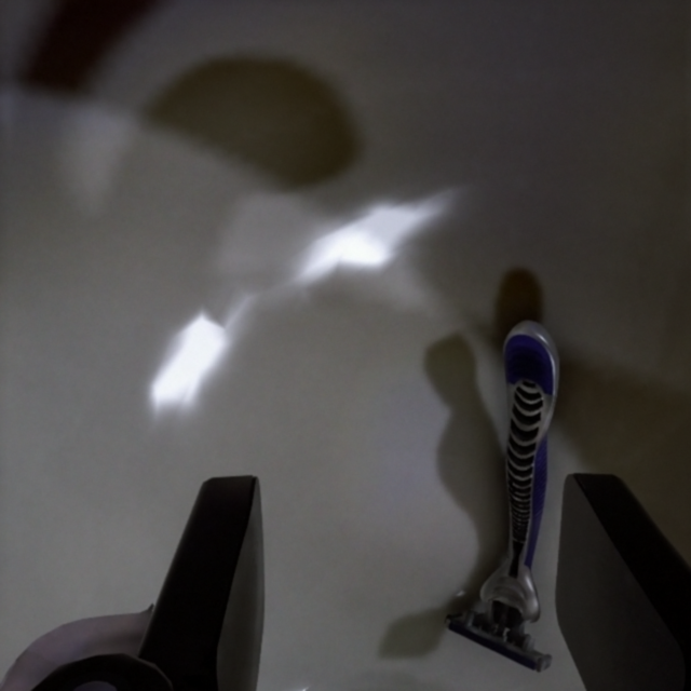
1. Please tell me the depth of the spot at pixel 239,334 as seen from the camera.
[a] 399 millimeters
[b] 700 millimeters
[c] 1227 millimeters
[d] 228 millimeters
d
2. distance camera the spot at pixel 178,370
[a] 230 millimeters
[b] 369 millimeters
a
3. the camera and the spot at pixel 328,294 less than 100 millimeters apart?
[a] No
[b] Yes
a
